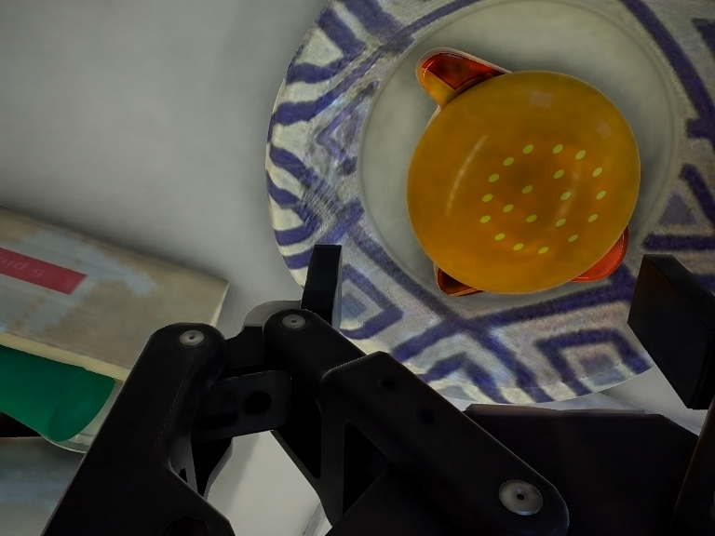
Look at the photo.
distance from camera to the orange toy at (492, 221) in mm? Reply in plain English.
The camera is 178mm from the orange toy at (492, 221).
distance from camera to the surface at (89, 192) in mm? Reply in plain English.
The camera is 213mm from the surface at (89, 192).
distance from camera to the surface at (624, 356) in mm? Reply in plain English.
The camera is 194mm from the surface at (624, 356).
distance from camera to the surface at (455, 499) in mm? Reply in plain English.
The camera is 74mm from the surface at (455, 499).
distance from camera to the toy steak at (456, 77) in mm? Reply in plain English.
The camera is 177mm from the toy steak at (456, 77).
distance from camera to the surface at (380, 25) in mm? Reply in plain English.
The camera is 155mm from the surface at (380, 25).
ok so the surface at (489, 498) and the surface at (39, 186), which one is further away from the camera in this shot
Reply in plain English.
The surface at (39, 186) sits farther back.
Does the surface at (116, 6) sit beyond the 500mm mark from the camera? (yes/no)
No
